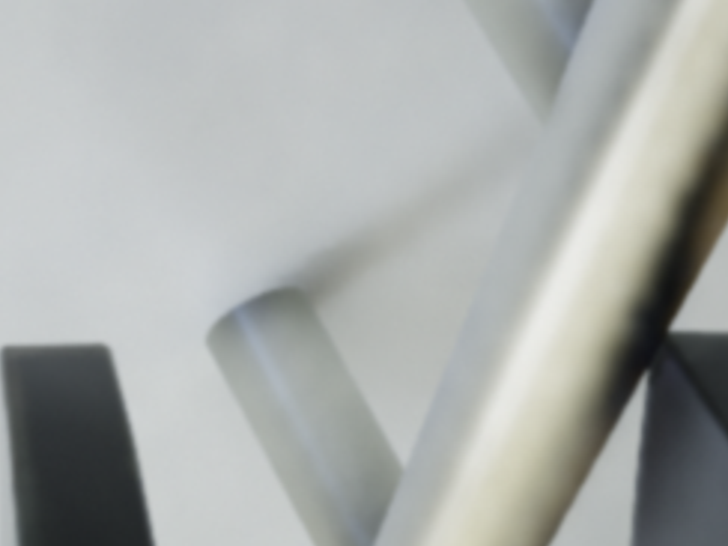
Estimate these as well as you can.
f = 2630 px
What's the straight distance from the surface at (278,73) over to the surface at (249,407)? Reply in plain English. The vector from the surface at (278,73) to the surface at (249,407) has a length of 41 mm.
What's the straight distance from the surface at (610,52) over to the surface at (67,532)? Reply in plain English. The vector from the surface at (610,52) to the surface at (67,532) has a length of 38 mm.
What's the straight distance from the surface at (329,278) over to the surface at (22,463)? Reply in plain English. The vector from the surface at (329,278) to the surface at (22,463) has a length of 82 mm.
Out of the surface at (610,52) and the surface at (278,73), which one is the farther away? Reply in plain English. Comparing the surface at (278,73) and the surface at (610,52), the more distant object is the surface at (278,73).
